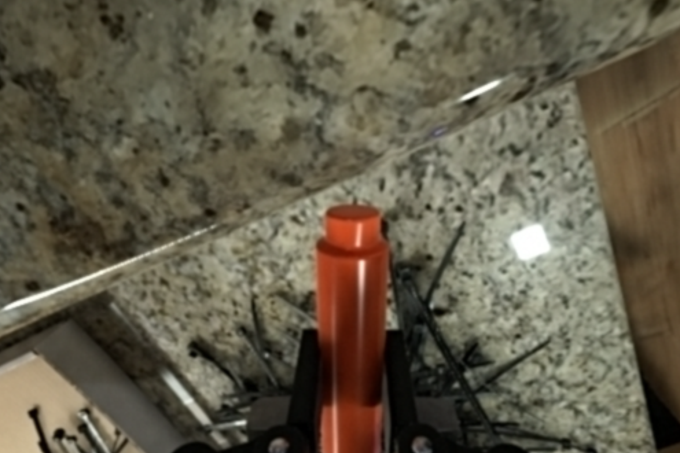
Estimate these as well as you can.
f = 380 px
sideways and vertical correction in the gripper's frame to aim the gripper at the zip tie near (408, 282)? right 41 millimeters, down 57 millimeters
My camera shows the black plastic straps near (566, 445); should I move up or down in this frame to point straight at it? down
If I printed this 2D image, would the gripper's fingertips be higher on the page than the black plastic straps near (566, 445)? yes
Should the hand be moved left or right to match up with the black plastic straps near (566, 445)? right
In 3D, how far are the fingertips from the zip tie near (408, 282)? around 144 millimeters
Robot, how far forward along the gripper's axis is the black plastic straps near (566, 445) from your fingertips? around 86 millimeters
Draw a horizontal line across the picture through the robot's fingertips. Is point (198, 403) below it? yes
